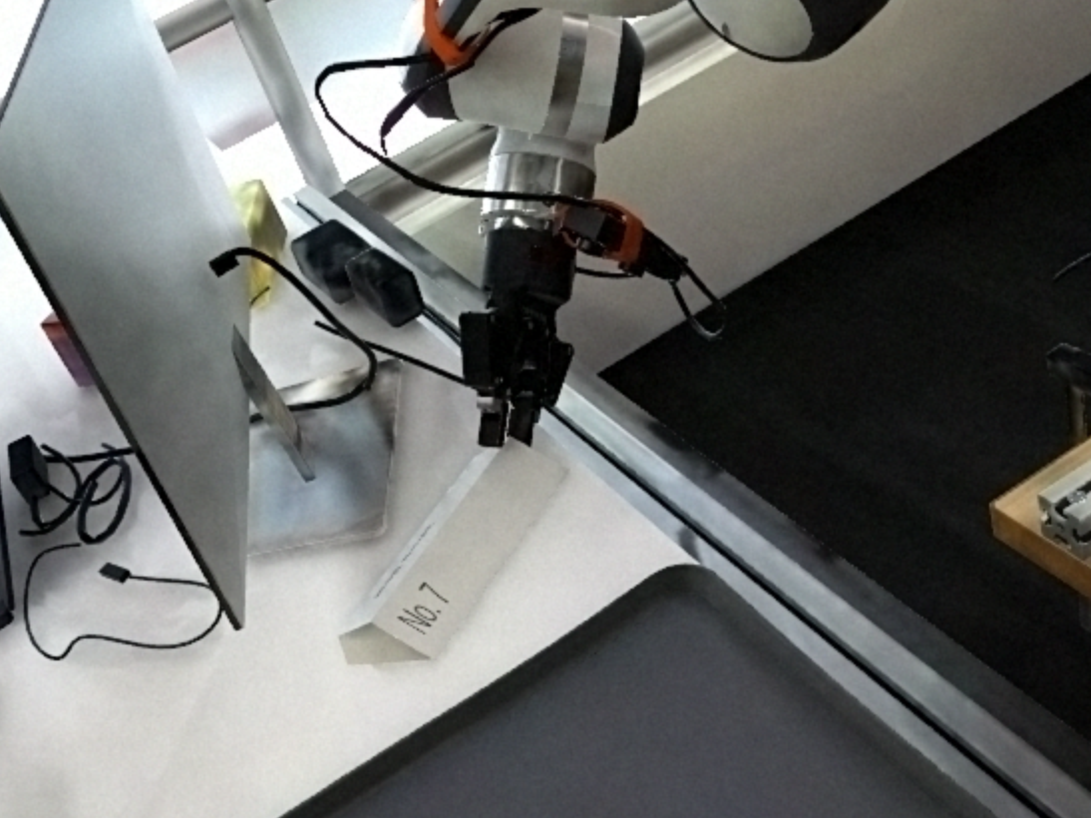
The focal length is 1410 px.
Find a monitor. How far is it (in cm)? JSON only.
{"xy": [70, 184], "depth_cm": 87.0}
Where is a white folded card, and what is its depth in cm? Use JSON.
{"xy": [415, 621], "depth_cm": 104.0}
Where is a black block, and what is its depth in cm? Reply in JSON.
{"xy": [399, 296], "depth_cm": 137.5}
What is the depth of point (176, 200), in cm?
110.9
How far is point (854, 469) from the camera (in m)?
2.152
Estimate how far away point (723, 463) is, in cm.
226.0
